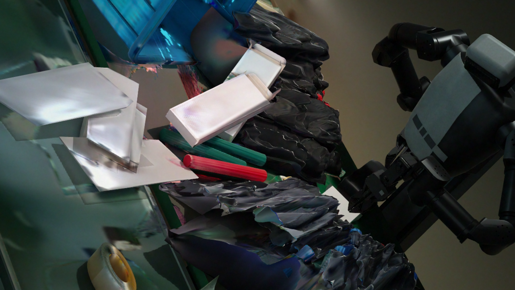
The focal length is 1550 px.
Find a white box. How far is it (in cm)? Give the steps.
Location: (186, 117)
Edge pixels: (211, 88), (231, 127)
Apparent size = √((231 − 211)² + (127 − 88)²) = 44 px
Actual size ≈ 13.4 cm
Distance = focal length × actual size ÷ apparent size = 1550 × 13.4 ÷ 44 = 472.0 cm
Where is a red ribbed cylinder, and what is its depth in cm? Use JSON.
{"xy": [231, 171], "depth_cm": 450.6}
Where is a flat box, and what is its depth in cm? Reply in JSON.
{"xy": [73, 98], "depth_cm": 425.4}
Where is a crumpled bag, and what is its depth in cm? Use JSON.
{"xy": [298, 203], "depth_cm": 429.0}
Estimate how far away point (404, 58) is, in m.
5.226
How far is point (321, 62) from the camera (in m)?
5.025
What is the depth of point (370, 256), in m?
4.232
